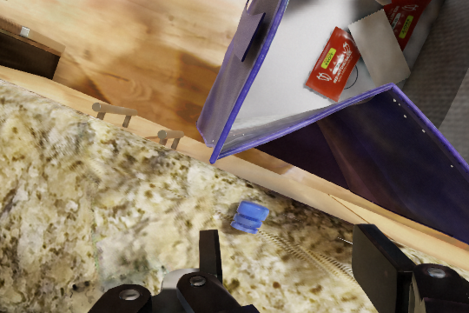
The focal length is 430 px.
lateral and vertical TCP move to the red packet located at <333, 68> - 5.2 inches right and 2.3 inches up
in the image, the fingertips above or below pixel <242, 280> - above
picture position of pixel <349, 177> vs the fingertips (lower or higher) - higher
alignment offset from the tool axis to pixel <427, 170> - 4.2 inches right and 0.2 inches up
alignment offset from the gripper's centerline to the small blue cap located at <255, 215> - 0.5 inches right and 1.9 inches down
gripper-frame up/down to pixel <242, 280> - 4.4 inches down
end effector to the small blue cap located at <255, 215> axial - 6.1 inches
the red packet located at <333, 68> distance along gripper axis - 14.8 inches
